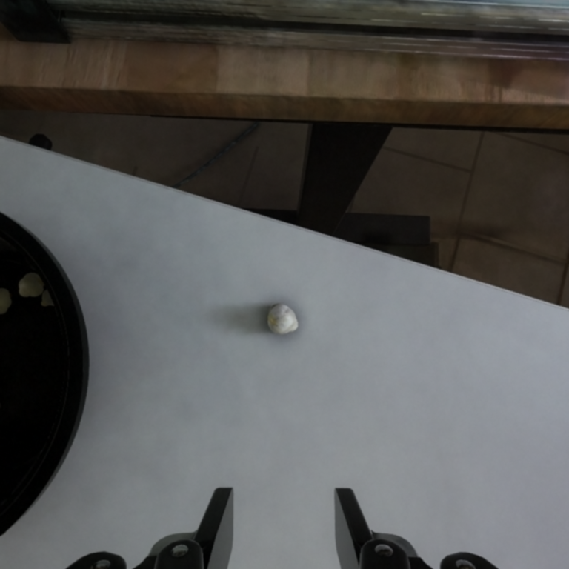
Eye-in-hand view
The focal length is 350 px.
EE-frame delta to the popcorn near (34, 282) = left 5.9 inches; up 3.9 inches; forward 2.4 inches
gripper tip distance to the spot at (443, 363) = 5.4 inches
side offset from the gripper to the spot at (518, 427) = right 5.7 inches
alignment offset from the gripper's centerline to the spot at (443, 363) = right 3.9 inches; up 1.9 inches
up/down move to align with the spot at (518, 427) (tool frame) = up 0.4 inches
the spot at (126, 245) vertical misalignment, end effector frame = up 4.9 inches
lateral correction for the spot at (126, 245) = left
